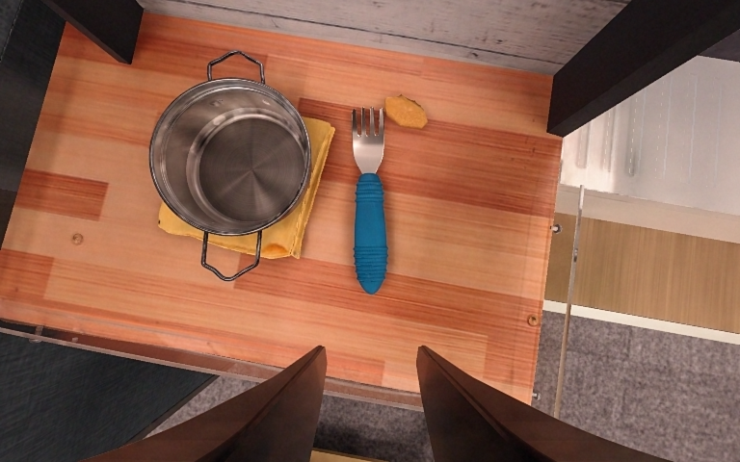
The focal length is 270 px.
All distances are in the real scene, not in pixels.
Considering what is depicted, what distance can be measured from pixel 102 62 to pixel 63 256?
152 mm

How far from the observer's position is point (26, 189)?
206mm

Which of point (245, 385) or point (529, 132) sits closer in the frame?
point (529, 132)

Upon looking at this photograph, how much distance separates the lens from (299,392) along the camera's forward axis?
0.230 feet

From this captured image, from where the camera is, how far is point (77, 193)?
0.673 feet

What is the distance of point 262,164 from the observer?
19.7 centimetres

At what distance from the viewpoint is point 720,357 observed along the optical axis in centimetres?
77.2

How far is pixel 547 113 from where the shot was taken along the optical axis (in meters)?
0.21

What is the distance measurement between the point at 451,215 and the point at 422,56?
127 mm

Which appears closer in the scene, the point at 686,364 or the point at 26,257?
the point at 26,257

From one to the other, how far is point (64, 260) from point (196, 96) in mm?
159

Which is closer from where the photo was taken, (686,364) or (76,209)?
(76,209)

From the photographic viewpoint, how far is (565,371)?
30.30 inches

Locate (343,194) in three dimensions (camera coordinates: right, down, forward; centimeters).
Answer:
(-2.0, -2.7, 20.5)

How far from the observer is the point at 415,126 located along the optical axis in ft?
0.67

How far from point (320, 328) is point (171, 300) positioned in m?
0.11

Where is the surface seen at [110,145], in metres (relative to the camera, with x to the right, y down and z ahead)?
(-0.198, -0.065, 0.208)
